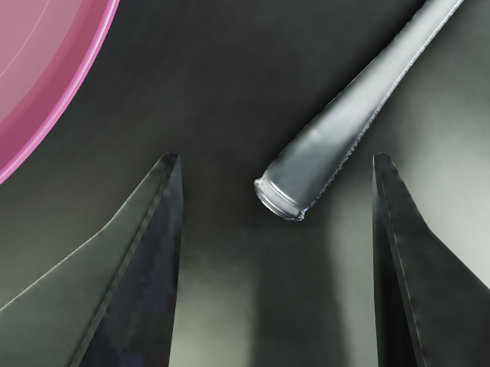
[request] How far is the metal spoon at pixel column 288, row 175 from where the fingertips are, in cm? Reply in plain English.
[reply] Right now, the metal spoon at pixel column 288, row 175 is 2.3 cm from the gripper tips.
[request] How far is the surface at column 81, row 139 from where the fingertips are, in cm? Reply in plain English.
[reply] Right now, the surface at column 81, row 139 is 5.2 cm from the gripper tips.
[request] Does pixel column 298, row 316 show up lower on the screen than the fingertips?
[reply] Yes.
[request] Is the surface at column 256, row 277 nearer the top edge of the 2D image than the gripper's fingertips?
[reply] No.
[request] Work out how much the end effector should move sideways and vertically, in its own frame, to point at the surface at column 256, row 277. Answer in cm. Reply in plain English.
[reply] The sideways and vertical offset from the gripper's axis to the surface at column 256, row 277 is 0.7 cm left and 3.4 cm down.
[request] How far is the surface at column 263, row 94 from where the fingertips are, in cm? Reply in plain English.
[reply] Right now, the surface at column 263, row 94 is 2.9 cm from the gripper tips.
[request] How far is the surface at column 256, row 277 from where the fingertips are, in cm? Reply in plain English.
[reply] Right now, the surface at column 256, row 277 is 3.9 cm from the gripper tips.
